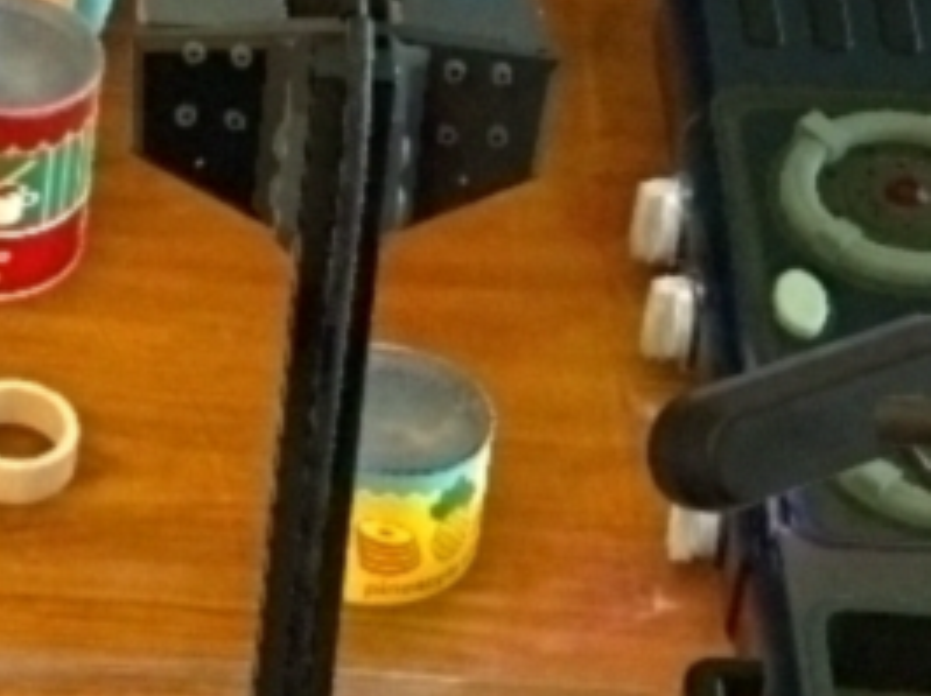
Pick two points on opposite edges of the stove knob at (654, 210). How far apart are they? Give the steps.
Real span ≈ 2.9 cm
Edges: (654, 178), (654, 265)
Apparent span = 265 − 178 = 87 px
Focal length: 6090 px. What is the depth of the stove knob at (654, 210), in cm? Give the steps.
Distance from the camera = focal length × real span / apparent span = 6090 × 2.9 / 87 = 203.0 cm
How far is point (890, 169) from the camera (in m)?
2.023
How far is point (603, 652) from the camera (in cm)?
190.1
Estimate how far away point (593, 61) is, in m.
2.124
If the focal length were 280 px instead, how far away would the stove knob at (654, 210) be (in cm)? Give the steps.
Distance from the camera = focal length × real span / apparent span = 280 × 2.9 / 87 = 9.3 cm
